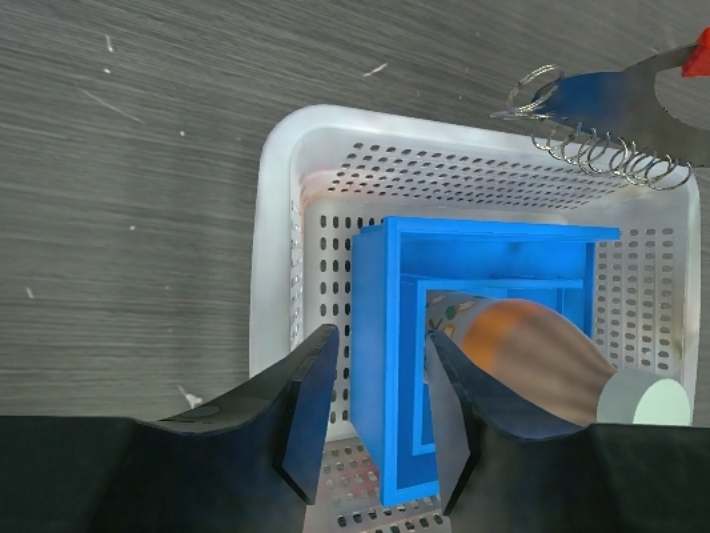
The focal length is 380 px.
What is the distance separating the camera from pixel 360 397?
0.943 feet

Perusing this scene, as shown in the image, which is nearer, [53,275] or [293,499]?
[293,499]

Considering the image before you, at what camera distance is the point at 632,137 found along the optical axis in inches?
7.51

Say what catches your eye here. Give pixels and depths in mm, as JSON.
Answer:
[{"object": "white plastic basket", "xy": [301, 165], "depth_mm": 223}]

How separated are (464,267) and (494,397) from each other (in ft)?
0.885

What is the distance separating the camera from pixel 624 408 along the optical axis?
14.7cm

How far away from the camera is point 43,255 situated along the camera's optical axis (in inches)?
9.88

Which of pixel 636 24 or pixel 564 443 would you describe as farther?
pixel 636 24

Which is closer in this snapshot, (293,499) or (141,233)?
(293,499)

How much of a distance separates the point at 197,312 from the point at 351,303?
11.4 centimetres

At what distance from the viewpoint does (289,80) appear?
294 millimetres

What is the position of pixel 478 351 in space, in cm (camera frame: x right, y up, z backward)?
(6.8, -4.6, -20.6)

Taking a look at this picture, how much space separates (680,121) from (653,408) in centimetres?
12.9

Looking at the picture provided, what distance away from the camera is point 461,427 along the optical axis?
84 mm

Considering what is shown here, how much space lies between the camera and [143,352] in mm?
271

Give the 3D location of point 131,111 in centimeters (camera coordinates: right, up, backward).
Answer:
(-14.8, 10.3, -26.3)

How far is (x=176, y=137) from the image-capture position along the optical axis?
10.70 inches

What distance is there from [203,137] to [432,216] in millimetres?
191
